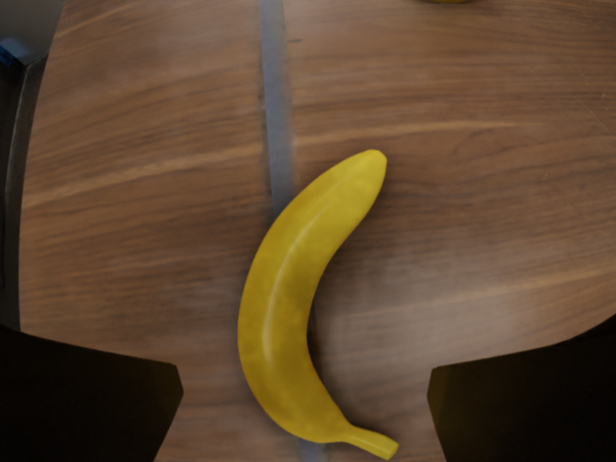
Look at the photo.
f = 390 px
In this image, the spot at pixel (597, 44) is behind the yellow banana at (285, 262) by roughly 4.5 cm.
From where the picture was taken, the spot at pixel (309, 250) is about 19.1 cm away.
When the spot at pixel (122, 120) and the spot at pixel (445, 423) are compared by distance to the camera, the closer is the spot at pixel (445, 423).
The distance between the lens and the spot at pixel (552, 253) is 20.7 cm.
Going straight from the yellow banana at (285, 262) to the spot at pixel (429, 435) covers 12.9 cm.
